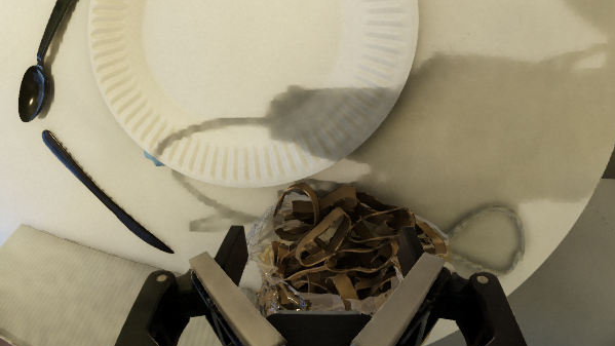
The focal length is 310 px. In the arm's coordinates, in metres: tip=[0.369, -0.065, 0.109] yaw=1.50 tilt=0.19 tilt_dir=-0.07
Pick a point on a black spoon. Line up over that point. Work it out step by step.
Black spoon: at (30, 90)
Where the gripper would land: (324, 164)
Error right in the image: about -0.269 m
Error up in the image: about 0.092 m
Image right, in the arm's axes = (cos(yaw), sin(yaw)) = (cos(1.50), sin(1.50)) = (0.071, 0.997)
Image up, in the arm's axes = (-sin(yaw), cos(yaw)) = (-0.997, 0.071)
Move = error right * image right + error up * image up = -0.269 * (0.071, 0.997) + 0.092 * (-0.997, 0.071) = (-0.111, -0.262) m
Goal = tip + move = (0.369, -0.065) + (-0.111, -0.262) = (0.258, -0.327) m
Distance to move = sqrt((-0.111)^2 + (-0.262)^2) = 0.285 m
Lined up before moving (within 0.02 m)? 0.285 >= 0.02, so no
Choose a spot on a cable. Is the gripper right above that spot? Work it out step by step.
Cable: at (467, 261)
Where the gripper would land: (324, 164)
Error right in the image: about 0.149 m
Error up in the image: about -0.109 m
Image right, in the arm's axes = (cos(yaw), sin(yaw)) = (cos(1.50), sin(1.50)) = (0.071, 0.997)
Image up, in the arm's axes = (-sin(yaw), cos(yaw)) = (-0.997, 0.071)
Move = error right * image right + error up * image up = 0.149 * (0.071, 0.997) + (-0.109) * (-0.997, 0.071) = (0.119, 0.141) m
Goal = tip + move = (0.369, -0.065) + (0.119, 0.141) = (0.488, 0.076) m
Distance to move = sqrt(0.119^2 + 0.141^2) = 0.185 m
Lined up (within 0.02 m)? 0.185 >= 0.02, so no
